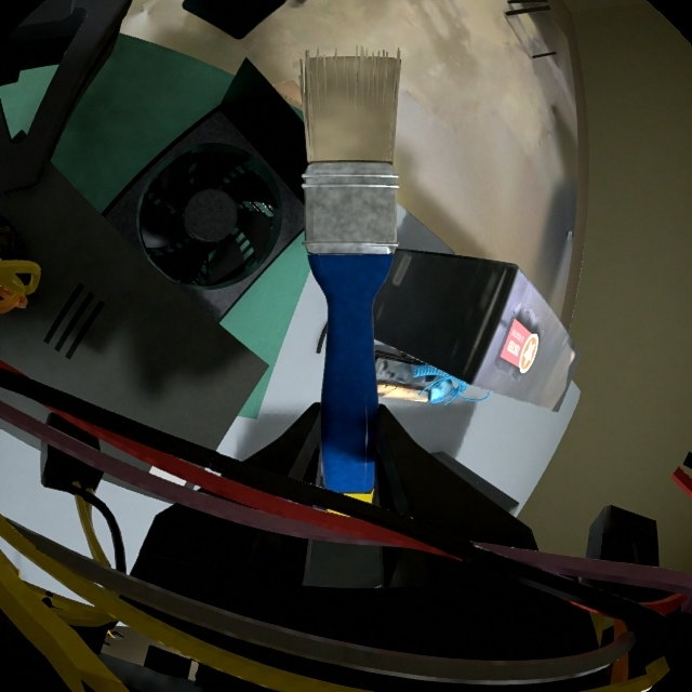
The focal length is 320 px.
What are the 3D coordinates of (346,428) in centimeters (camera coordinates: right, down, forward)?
(0.0, 2.8, 10.4)

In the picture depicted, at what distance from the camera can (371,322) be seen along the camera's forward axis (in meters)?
0.095

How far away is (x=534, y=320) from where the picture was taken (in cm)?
25.1

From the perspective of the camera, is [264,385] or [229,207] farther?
[264,385]

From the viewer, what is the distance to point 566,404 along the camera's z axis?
3.169 feet

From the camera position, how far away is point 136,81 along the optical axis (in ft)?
0.490

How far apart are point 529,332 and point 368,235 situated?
22.9 centimetres

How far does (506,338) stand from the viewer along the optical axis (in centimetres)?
22.9

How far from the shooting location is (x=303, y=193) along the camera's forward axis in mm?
253

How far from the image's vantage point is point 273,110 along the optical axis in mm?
169

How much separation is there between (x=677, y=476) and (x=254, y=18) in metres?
0.211

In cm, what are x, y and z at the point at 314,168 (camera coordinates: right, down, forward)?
(-0.9, -5.0, 8.0)

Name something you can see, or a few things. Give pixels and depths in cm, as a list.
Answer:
- dark grey box [509,347]: 23.6 cm
- black computer component [250,123]: 19.9 cm

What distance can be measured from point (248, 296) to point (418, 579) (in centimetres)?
26.0

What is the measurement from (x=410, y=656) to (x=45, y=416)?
0.125 metres

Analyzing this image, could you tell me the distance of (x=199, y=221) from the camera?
0.666 ft

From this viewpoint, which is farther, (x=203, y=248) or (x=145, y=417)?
(x=203, y=248)

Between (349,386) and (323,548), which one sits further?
(323,548)
